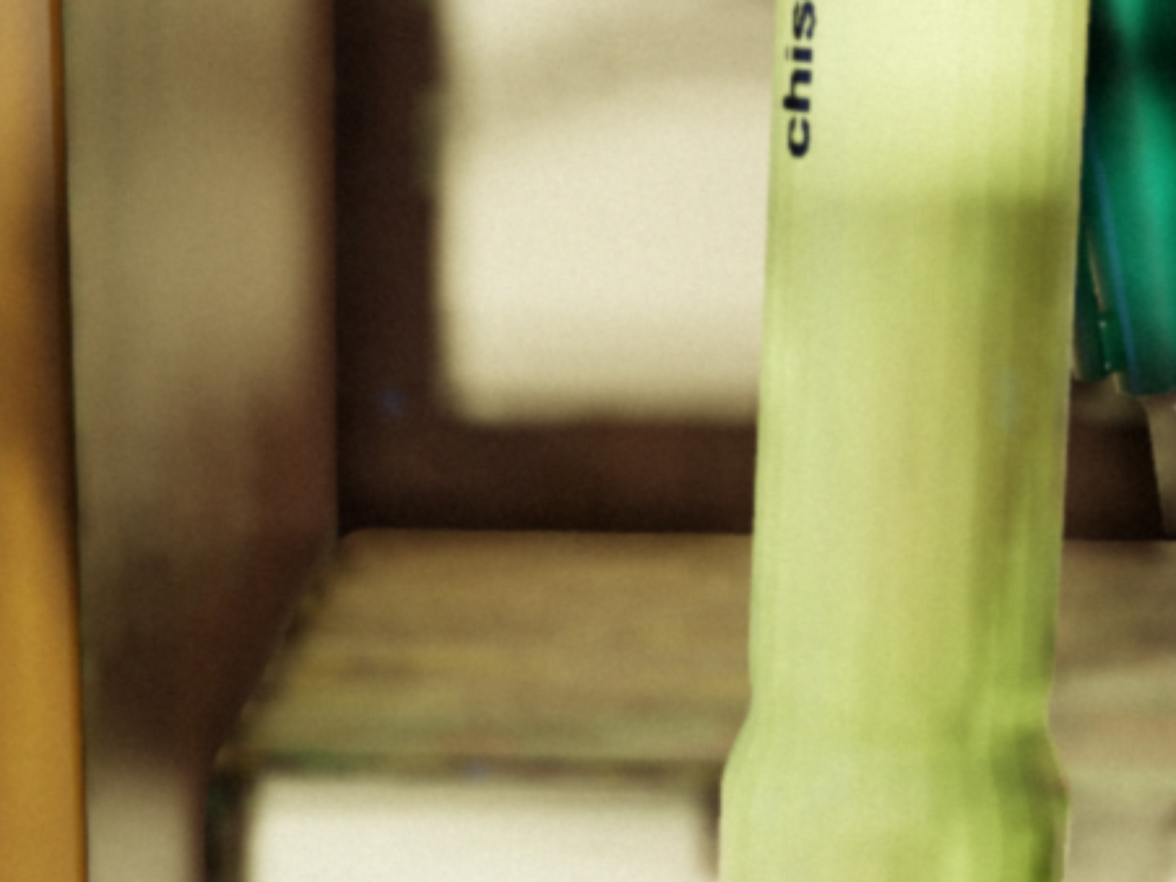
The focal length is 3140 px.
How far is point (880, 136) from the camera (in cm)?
14.3
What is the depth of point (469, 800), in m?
0.20
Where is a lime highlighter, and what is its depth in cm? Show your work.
Location: (896, 107)
Edge pixels: (762, 308), (1071, 320)
Size in the image = √((1071 - 762)² + (320 - 308)²) = 309 px
Actual size ≈ 1.4 cm
Depth = focal length · actual size / size in the image = 3140 · 1.4 / 309 = 14.2 cm
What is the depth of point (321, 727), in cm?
20.4
